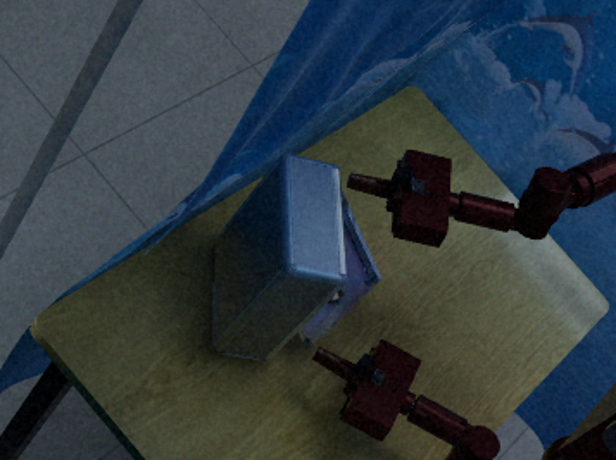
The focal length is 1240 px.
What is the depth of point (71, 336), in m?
1.847
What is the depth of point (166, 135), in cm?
308.9
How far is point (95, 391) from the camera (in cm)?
181.9
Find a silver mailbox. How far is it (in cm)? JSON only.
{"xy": [276, 290], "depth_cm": 179.8}
